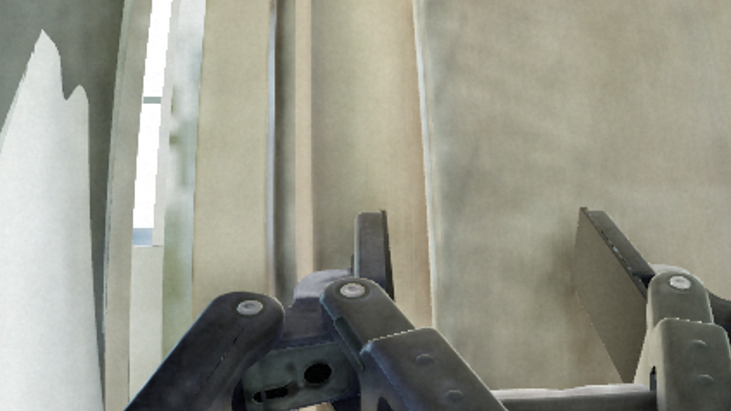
how far up or down should you move the gripper, in its own frame, to line up on pixel x=216, y=19 in m?
Answer:
Pixel x=216, y=19 is 0.054 meters up.
left or right of the jaws: pixel x=216, y=19
Answer:
Hmm, left.
Camera distance of pixel x=216, y=19 in m?
Answer:
About 0.162 meters from the camera.
